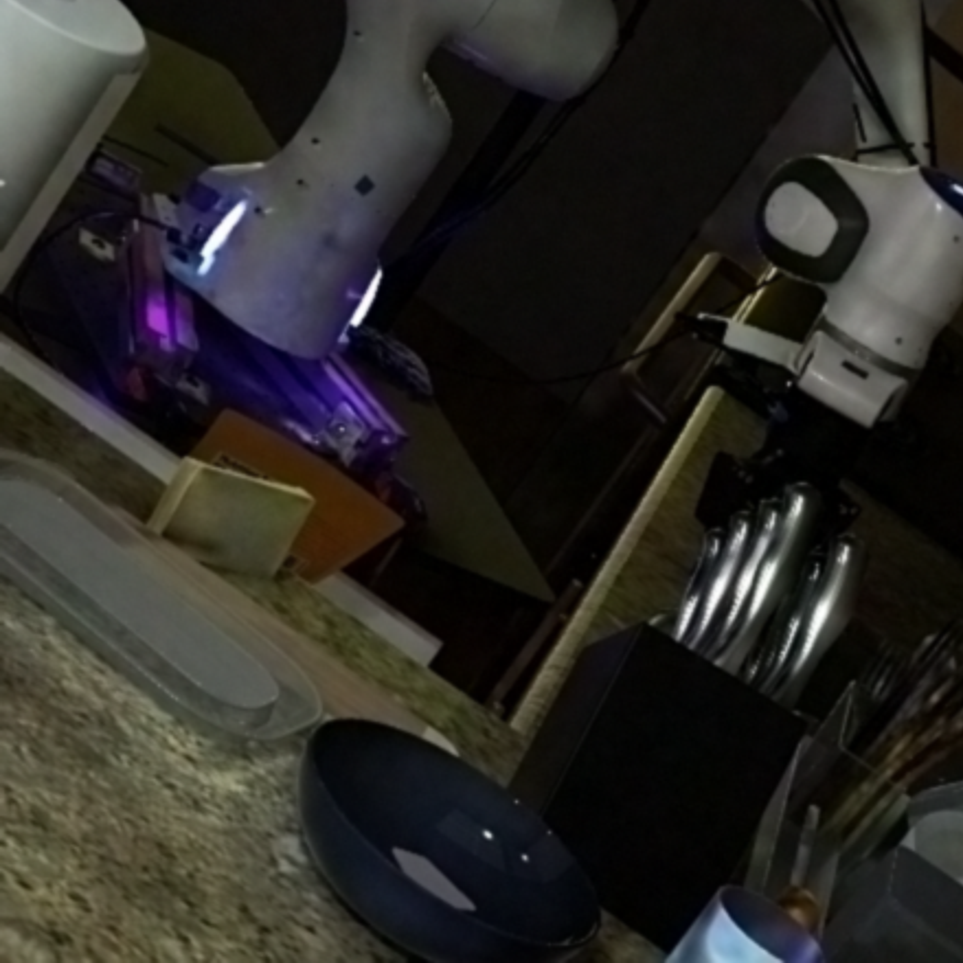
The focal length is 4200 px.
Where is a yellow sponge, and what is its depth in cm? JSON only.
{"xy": [189, 507], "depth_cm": 281.7}
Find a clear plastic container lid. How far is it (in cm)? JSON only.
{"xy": [38, 520], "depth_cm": 239.4}
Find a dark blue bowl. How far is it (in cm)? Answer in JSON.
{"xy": [525, 898], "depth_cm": 235.0}
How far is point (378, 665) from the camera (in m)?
2.888
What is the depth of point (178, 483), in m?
2.812
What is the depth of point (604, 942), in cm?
241.8
